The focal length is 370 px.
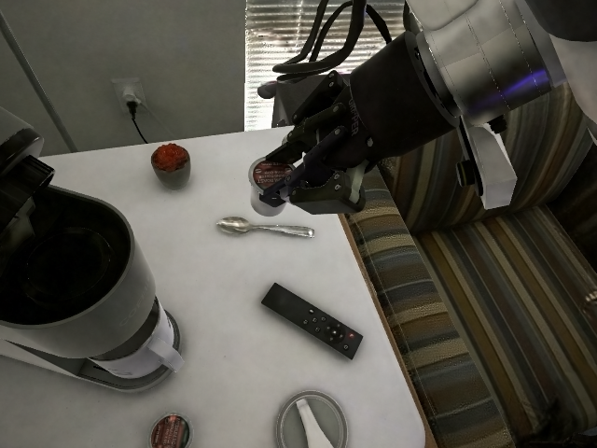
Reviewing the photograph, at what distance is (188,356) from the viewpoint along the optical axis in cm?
50.2

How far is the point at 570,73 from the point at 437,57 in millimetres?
83

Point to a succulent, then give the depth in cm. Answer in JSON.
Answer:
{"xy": [163, 160], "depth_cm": 59.7}

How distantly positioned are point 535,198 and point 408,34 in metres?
0.923

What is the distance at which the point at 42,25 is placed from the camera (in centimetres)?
82.8

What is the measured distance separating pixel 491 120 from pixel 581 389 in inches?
33.28

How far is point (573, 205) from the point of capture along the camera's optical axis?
3.384 feet

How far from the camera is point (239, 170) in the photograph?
0.680m

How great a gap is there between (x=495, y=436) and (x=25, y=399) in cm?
63.9

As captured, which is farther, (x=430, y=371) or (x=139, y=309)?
(x=430, y=371)

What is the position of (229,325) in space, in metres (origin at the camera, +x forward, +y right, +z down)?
(0.530, -0.099, 0.144)

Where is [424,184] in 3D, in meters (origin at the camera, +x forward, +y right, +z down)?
(0.811, 0.275, -0.086)

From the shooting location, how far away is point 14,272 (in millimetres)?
274

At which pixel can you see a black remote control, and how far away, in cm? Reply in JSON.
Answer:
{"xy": [332, 332], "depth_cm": 52.7}

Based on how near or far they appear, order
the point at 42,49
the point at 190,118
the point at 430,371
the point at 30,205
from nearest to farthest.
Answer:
1. the point at 30,205
2. the point at 430,371
3. the point at 42,49
4. the point at 190,118

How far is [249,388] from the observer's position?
1.608ft

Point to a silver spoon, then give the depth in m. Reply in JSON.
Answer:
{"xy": [239, 225], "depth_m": 0.617}

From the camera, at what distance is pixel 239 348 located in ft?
1.690

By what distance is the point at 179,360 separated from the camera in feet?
1.357

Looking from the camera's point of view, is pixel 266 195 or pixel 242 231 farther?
pixel 242 231
